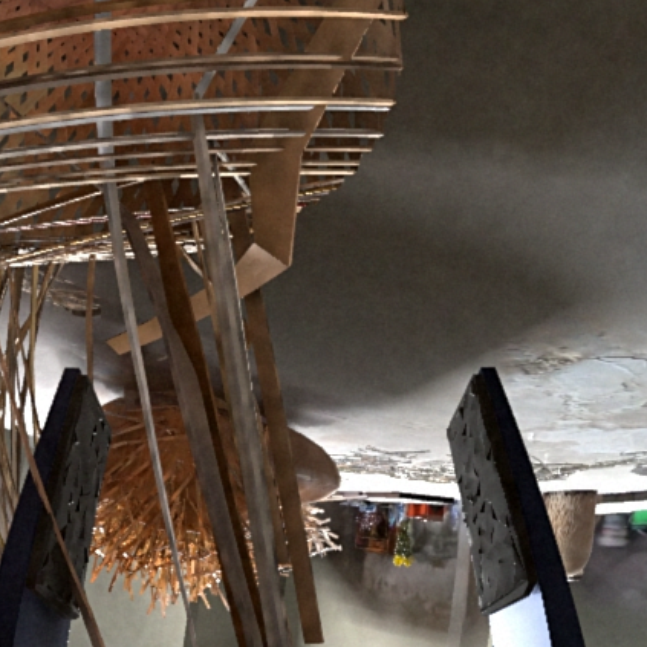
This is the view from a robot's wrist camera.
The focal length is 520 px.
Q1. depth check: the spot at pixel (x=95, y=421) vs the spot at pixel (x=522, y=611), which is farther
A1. The spot at pixel (x=95, y=421).

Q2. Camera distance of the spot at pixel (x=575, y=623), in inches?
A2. 2.9 inches.

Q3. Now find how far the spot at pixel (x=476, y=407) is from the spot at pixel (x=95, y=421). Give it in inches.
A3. 3.5 inches.

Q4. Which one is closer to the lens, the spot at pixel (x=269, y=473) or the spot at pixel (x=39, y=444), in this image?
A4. The spot at pixel (x=39, y=444).

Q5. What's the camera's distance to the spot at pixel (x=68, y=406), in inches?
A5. 3.9 inches.

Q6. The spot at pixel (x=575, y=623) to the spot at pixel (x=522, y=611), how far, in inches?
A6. 0.5 inches.

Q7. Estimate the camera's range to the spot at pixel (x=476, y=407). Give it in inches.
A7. 4.4 inches.

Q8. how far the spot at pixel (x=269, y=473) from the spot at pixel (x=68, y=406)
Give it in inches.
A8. 1.9 inches.

